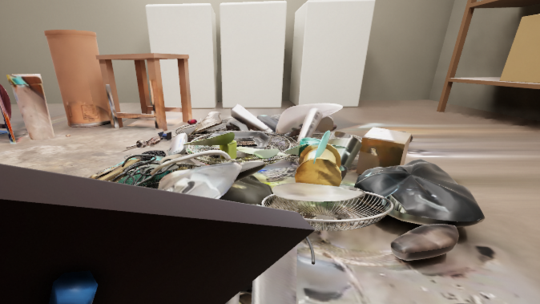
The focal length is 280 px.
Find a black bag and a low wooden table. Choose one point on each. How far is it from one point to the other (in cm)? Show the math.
Black bag: pixel (417, 187), depth ≈ 68.4 cm
Low wooden table: pixel (153, 68), depth ≈ 162.7 cm
Offset across the image ≈ 116.0 cm
Depth offset = 162.7 − 68.4 = 94.3 cm
Straight-line distance = √(offset across the image² + depth offset²) = √(116.0² + 94.3²) = 149.5 cm
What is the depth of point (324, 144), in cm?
65.6
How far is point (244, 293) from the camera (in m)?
0.440
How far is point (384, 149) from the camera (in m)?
0.946
